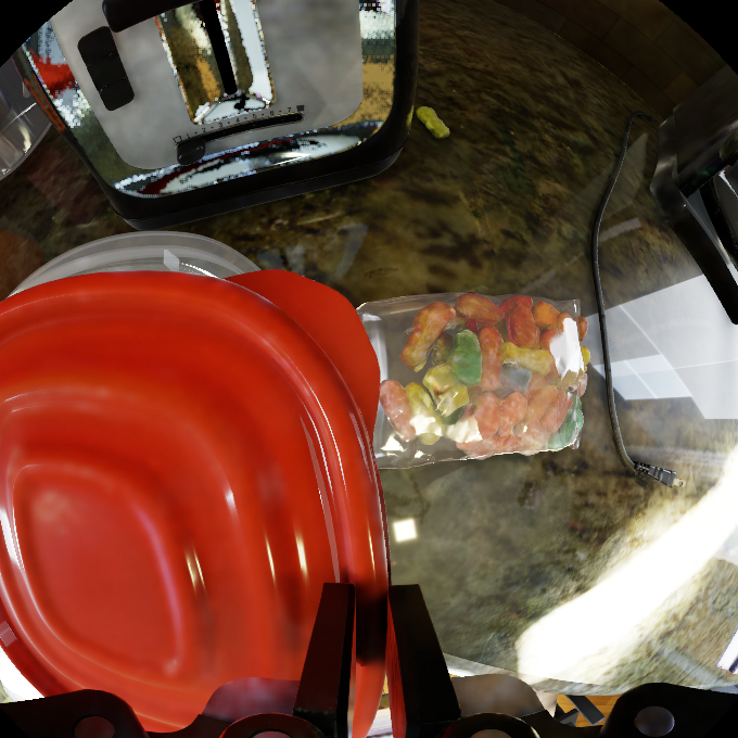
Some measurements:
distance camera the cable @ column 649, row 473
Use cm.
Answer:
15
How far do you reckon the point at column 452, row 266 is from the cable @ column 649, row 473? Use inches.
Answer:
7
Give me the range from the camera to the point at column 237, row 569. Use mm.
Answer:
60
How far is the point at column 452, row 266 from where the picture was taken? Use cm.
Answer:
17
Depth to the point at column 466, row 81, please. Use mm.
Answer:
193
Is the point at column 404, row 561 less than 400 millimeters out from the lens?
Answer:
yes
